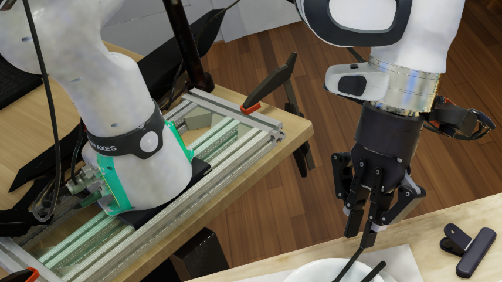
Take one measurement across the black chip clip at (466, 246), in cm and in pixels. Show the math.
Actual size: about 5.9 cm
Edge pixels: (443, 232), (483, 257)
Apparent size = sqrt((483 - 443)^2 + (257 - 232)^2) = 47 px
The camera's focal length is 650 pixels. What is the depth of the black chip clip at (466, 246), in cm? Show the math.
Distance from the camera = focal length * actual size / apparent size = 650 * 5.9 / 47 = 81.6 cm
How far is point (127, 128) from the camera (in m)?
0.988
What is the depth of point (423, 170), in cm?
236.4
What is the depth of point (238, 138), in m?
1.188
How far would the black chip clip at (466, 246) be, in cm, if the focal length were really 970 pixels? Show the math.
Distance from the camera = focal length * actual size / apparent size = 970 * 5.9 / 47 = 121.8 cm
